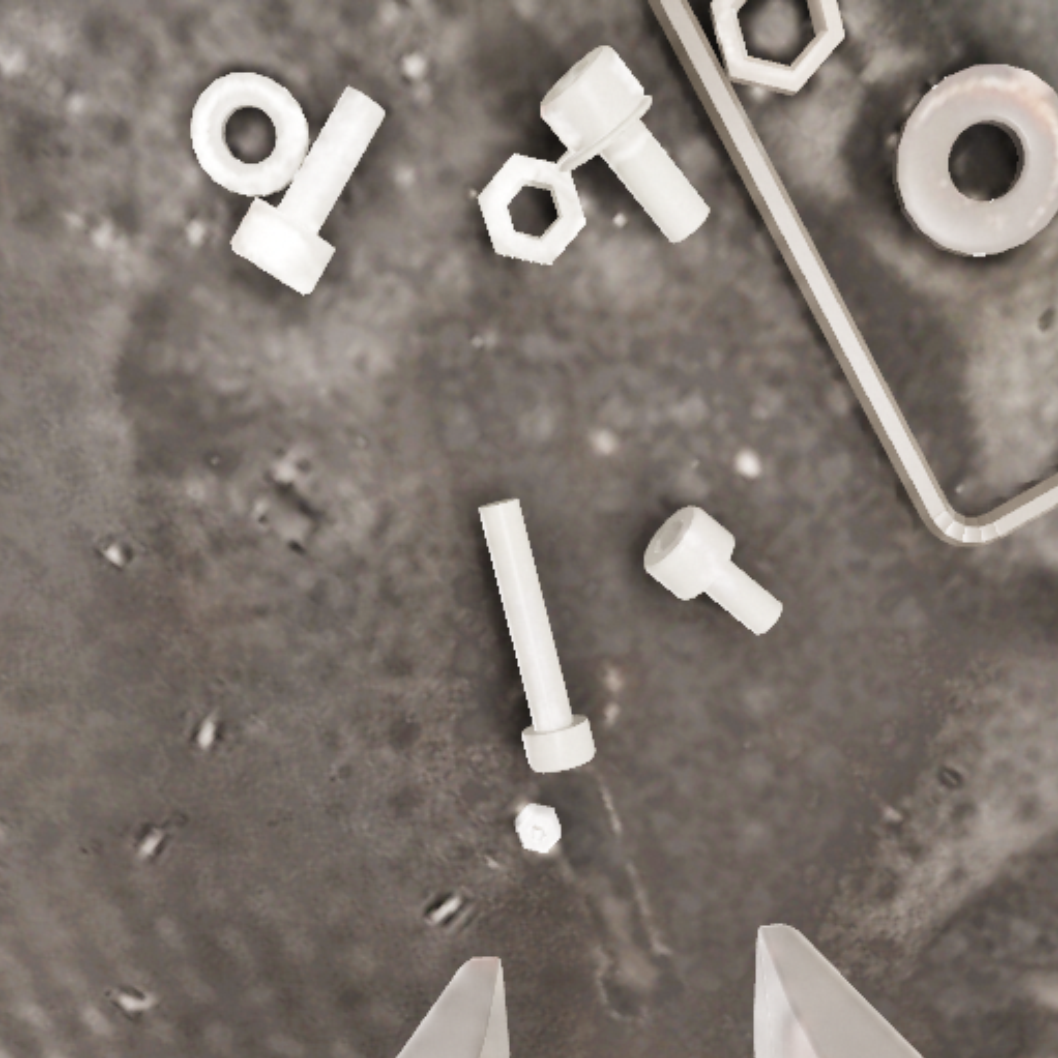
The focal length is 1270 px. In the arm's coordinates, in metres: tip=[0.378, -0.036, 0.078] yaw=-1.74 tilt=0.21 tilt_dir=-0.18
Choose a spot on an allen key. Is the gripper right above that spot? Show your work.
Allen key: at (698, 50)
Going straight down, the gripper lands at: (614, 786)
Offset right in the picture ≈ 0.012 m
Offset up in the picture ≈ 0.085 m
Picture right, in the arm's axes = (cos(yaw), sin(yaw)) = (cos(-1.74), sin(-1.74)) = (-0.168, -0.986)
Picture up, in the arm's axes = (-sin(yaw), cos(yaw)) = (0.986, -0.168)
Move = offset right · picture right + offset up · picture up = 0.012 · (-0.168, -0.986) + 0.085 · (0.986, -0.168) = (0.082, -0.026) m
New position = tip + move = (0.378, -0.036) + (0.082, -0.026) = (0.460, -0.062) m
Length of the move = √(0.082² + (-0.026)²) = 0.086 m
Lined up (within 0.02 m)? 0.086 ≥ 0.02, so no
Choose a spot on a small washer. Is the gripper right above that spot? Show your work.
Small washer: at (253, 179)
Going straight down, the gripper lands at: (614, 786)
Offset right in the picture ≈ -0.037 m
Offset up in the picture ≈ 0.075 m
Picture right, in the arm's axes = (cos(yaw), sin(yaw)) = (cos(-1.74), sin(-1.74)) = (-0.168, -0.986)
Picture up, in the arm's axes = (-sin(yaw), cos(yaw)) = (0.986, -0.168)
Move = offset right · picture right + offset up · picture up = -0.037 · (-0.168, -0.986) + 0.075 · (0.986, -0.168) = (0.080, 0.024) m
New position = tip + move = (0.378, -0.036) + (0.080, 0.024) = (0.458, -0.012) m
Length of the move = √(0.080² + 0.024²) = 0.084 m
Lined up (within 0.02 m)? 0.084 ≥ 0.02, so no
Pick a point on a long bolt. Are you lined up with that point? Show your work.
Long bolt: at (553, 742)
Going straight down, the gripper lands at: (614, 786)
Offset right in the picture ≈ -0.008 m
Offset up in the picture ≈ 0.010 m
Picture right, in the arm's axes = (cos(yaw), sin(yaw)) = (cos(-1.74), sin(-1.74)) = (-0.168, -0.986)
Picture up, in the arm's axes = (-sin(yaw), cos(yaw)) = (0.986, -0.168)
Move = offset right · picture right + offset up · picture up = -0.008 · (-0.168, -0.986) + 0.010 · (0.986, -0.168) = (0.011, 0.006) m
New position = tip + move = (0.378, -0.036) + (0.011, 0.006) = (0.389, -0.030) m
Length of the move = √(0.011² + 0.006²) = 0.013 m
Lined up (within 0.02 m)? 0.013 < 0.02, so yes
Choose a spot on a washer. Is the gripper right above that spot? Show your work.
Washer: at (1042, 162)
Going straight down, the gripper lands at: (614, 786)
Offset right in the picture ≈ 0.048 m
Offset up in the picture ≈ 0.073 m
Picture right, in the arm's axes = (cos(yaw), sin(yaw)) = (cos(-1.74), sin(-1.74)) = (-0.168, -0.986)
Picture up, in the arm's axes = (-sin(yaw), cos(yaw)) = (0.986, -0.168)
Move = offset right · picture right + offset up · picture up = 0.048 · (-0.168, -0.986) + 0.073 · (0.986, -0.168) = (0.064, -0.060) m
New position = tip + move = (0.378, -0.036) + (0.064, -0.060) = (0.442, -0.096) m
Length of the move = √(0.064² + (-0.060)²) = 0.088 m
Lined up (within 0.02 m)? 0.088 ≥ 0.02, so no
